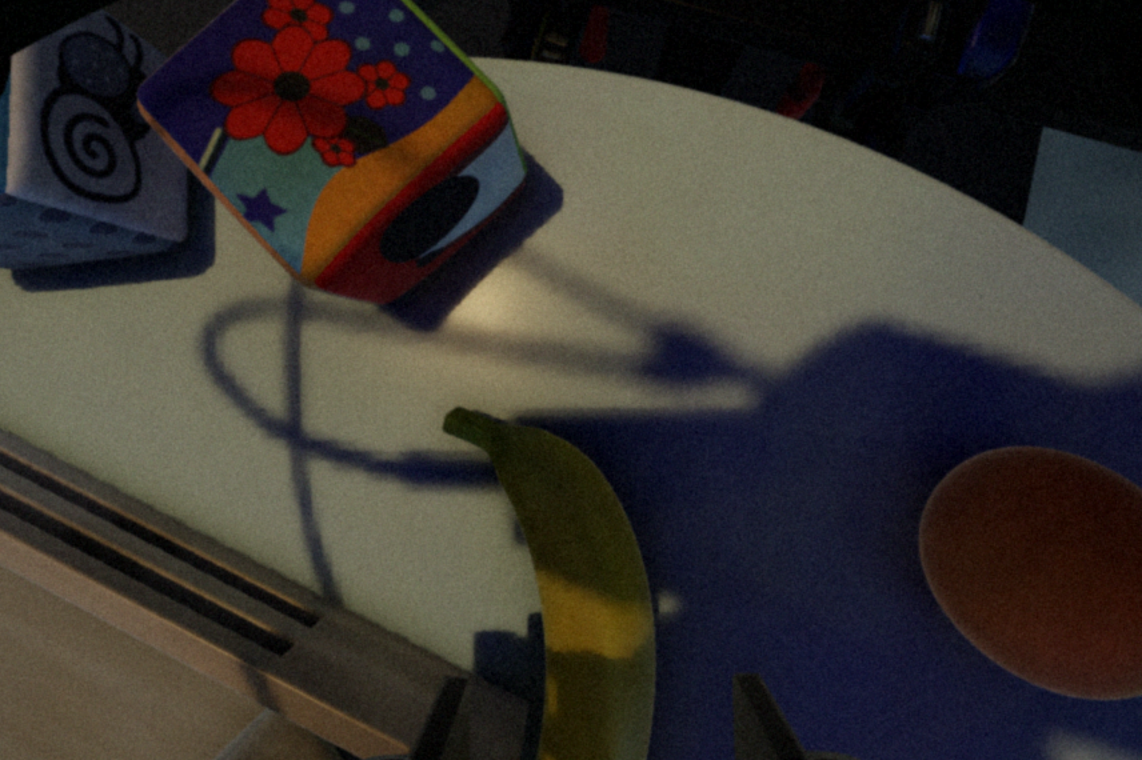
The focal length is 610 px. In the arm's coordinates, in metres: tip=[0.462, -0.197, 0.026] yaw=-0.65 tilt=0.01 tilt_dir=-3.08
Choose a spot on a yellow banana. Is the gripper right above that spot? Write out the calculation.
Yellow banana: pixel (578, 607)
Spot straight below the gripper: (597, 646)
Gap right in the picture ≈ -0.006 m
Gap up in the picture ≈ 0.012 m
Picture right, in the arm's axes = (cos(yaw), sin(yaw)) = (cos(-0.65), sin(-0.65)) = (0.796, -0.605)
Picture up, in the arm's axes = (-sin(yaw), cos(yaw)) = (0.605, 0.796)
Move = gap right × picture right + gap up × picture up = -0.006 × (0.796, -0.605) + 0.012 × (0.605, 0.796) = (0.002, 0.013) m
New position = tip + move = (0.462, -0.197) + (0.002, 0.013) = (0.464, -0.184) m
Distance to move = √(0.002² + 0.013²) = 0.013 m
Lined up (within 0.02 m)? 0.013 < 0.02, so yes
